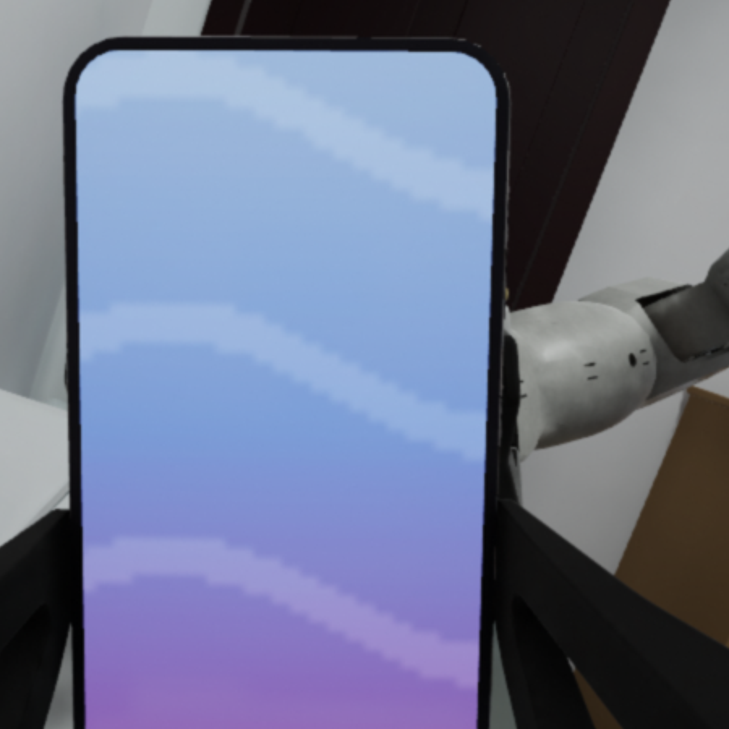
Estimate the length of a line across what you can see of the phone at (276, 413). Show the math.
True span: about 6.8 cm
Endpoints: (68, 413), (501, 413)
Span in pixels = 501 - 68 = 433 px
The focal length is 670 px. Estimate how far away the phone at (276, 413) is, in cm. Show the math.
Depth = focal length * true span / span in pixels = 670 * 6.8 / 433 = 10.5 cm
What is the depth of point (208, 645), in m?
0.108
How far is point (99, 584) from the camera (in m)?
0.108
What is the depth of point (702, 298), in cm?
58.0
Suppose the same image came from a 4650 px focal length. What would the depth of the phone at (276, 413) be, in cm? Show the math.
Depth = focal length * true span / span in pixels = 4650 * 6.8 / 433 = 73.0 cm
